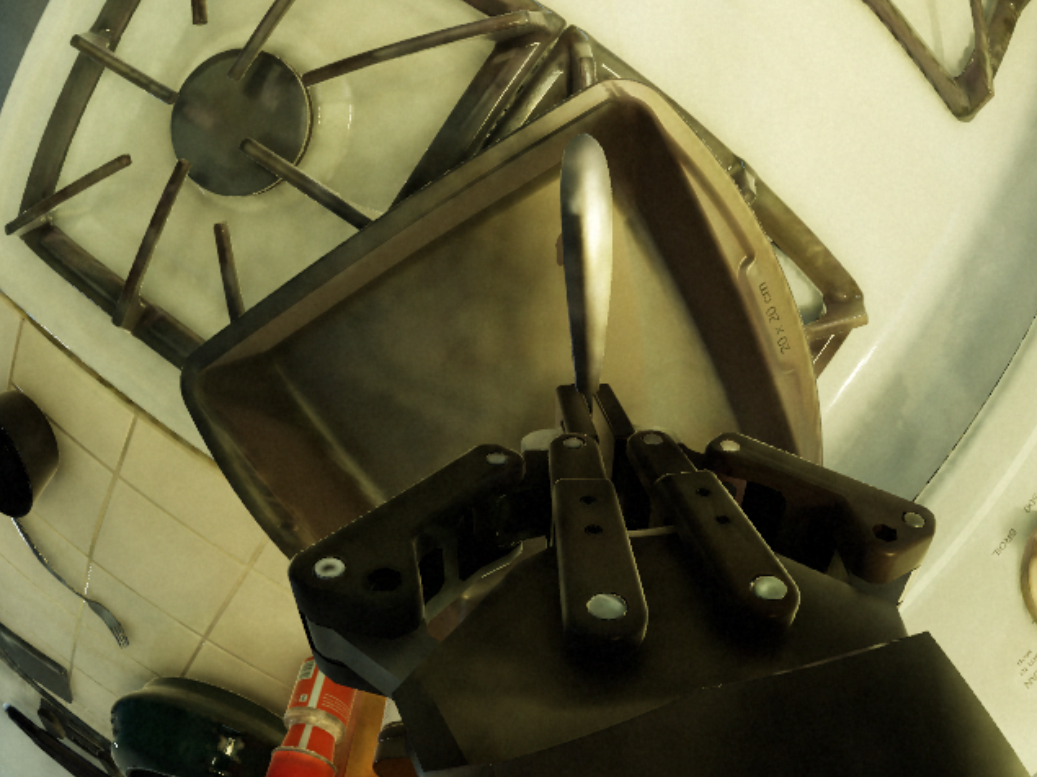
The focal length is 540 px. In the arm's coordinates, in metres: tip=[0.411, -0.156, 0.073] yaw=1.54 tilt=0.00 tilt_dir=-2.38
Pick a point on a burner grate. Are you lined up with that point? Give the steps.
Burner grate: pixel (503, 20)
Where the gripper would land: (556, 342)
Offset right in the image ≈ -0.020 m
Offset up in the image ≈ 0.141 m
Image right, in the arm's axes = (cos(yaw), sin(yaw)) = (cos(1.54), sin(1.54)) = (0.031, 1.000)
Image up, in the arm's axes = (-sin(yaw), cos(yaw)) = (-1.000, 0.031)
Move = offset right × image right + offset up × image up = -0.020 × (0.031, 1.000) + 0.141 × (-1.000, 0.031) = (-0.142, -0.016) m
New position = tip + move = (0.411, -0.156) + (-0.142, -0.016) = (0.269, -0.172) m
Length of the move = √((-0.142)² + (-0.016)²) = 0.143 m
Lined up (within 0.02 m)? 0.143 ≥ 0.02, so no
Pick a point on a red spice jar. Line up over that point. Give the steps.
Red spice jar: pixel (322, 697)
Where the gripper would land: (556, 342)
Offset right in the image ≈ -0.147 m
Offset up in the image ≈ -0.249 m
Image right, in the arm's axes = (cos(yaw), sin(yaw)) = (cos(1.54), sin(1.54)) = (0.031, 1.000)
Image up, in the arm's axes = (-sin(yaw), cos(yaw)) = (-1.000, 0.031)
Move = offset right × image right + offset up × image up = -0.147 × (0.031, 1.000) + (-0.249) × (-1.000, 0.031) = (0.244, -0.155) m
New position = tip + move = (0.411, -0.156) + (0.244, -0.155) = (0.655, -0.311) m
Length of the move = √(0.244² + (-0.155)²) = 0.289 m
Lined up to begin with (within 0.02 m)? 0.289 ≥ 0.02, so no
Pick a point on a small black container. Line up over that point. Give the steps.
Small black container: pixel (12, 425)
Where the gripper would land: (556, 342)
Offset right in the image ≈ -0.335 m
Offset up in the image ≈ -0.046 m
Image right, in the arm's axes = (cos(yaw), sin(yaw)) = (cos(1.54), sin(1.54)) = (0.031, 1.000)
Image up, in the arm's axes = (-sin(yaw), cos(yaw)) = (-1.000, 0.031)
Move = offset right × image right + offset up × image up = -0.335 × (0.031, 1.000) + (-0.046) × (-1.000, 0.031) = (0.036, -0.336) m
New position = tip + move = (0.411, -0.156) + (0.036, -0.336) = (0.447, -0.492) m
Length of the move = √(0.036² + (-0.336)²) = 0.338 m
Lined up to begin with (within 0.02 m)? 0.338 ≥ 0.02, so no
